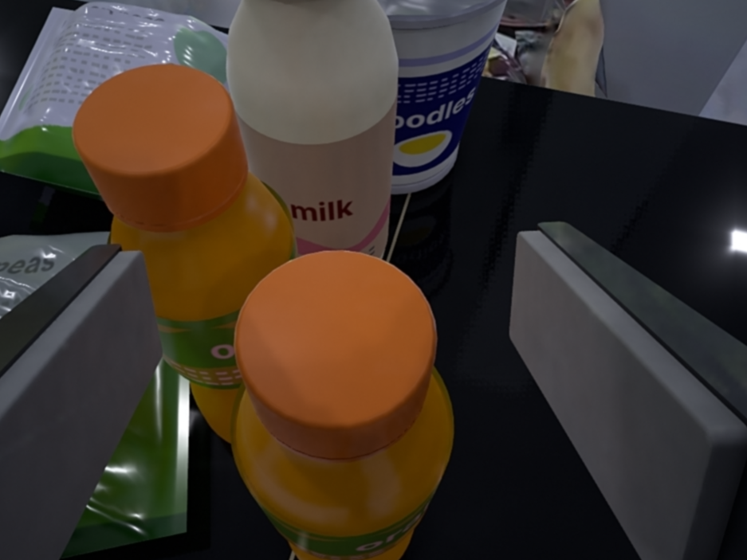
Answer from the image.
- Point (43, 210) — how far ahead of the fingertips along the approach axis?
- 22.4cm in the pointing direction.
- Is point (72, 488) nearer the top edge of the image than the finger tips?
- No.
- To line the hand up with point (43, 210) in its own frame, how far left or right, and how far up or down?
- Go 14.9cm left and 4.9cm down.
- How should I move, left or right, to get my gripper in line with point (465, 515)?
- Should be right.
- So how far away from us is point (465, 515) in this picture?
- Approximately 23.0cm.
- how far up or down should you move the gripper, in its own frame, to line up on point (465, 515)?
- Estimate: 13.5cm down.
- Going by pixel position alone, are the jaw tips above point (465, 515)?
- Yes.
